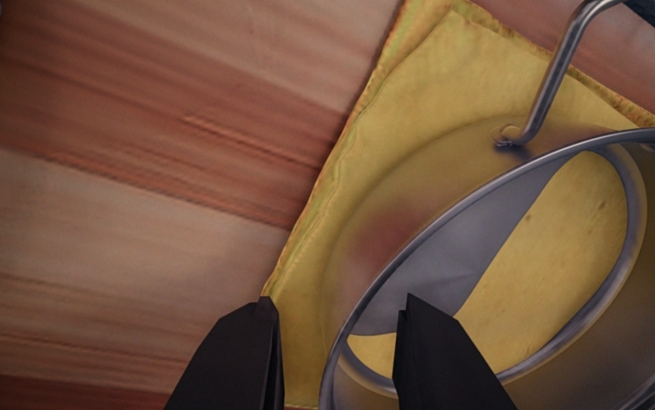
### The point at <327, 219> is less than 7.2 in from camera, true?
Yes

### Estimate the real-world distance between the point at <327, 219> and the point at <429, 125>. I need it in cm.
Looks like 3.0 cm.

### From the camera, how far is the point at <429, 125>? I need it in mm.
The point at <429, 125> sits about 96 mm away.

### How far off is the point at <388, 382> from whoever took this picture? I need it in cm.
Around 13.1 cm.

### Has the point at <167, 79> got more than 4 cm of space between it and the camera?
Yes

